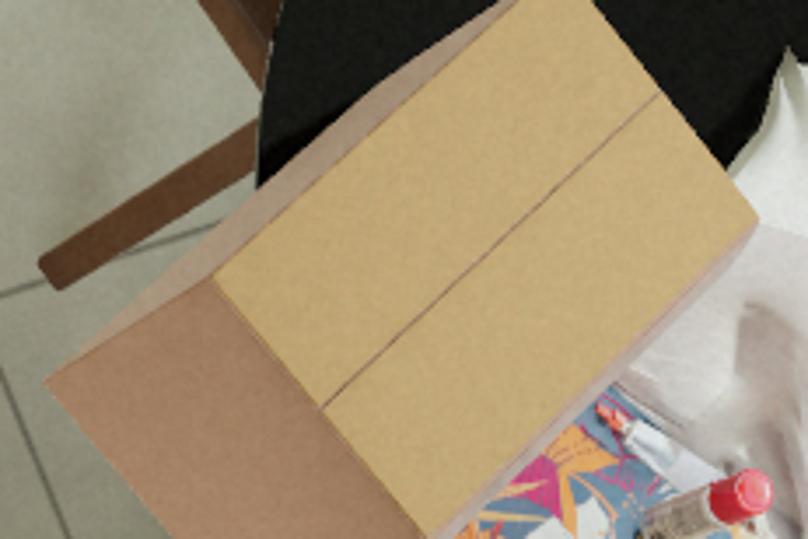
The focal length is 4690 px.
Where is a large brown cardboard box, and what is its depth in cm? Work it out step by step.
Position in the image: (470, 218)
Edges: (168, 532), (664, 92)
Span in the image = sqrt((664 - 168)^2 + (532 - 92)^2) = 663 px
Physical span: about 48.7 cm
Distance = focal length * physical span / span in the image = 4690 * 48.7 / 663 = 344.5 cm
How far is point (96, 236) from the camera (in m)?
4.24
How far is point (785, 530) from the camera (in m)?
3.79
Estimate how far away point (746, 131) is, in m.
3.85
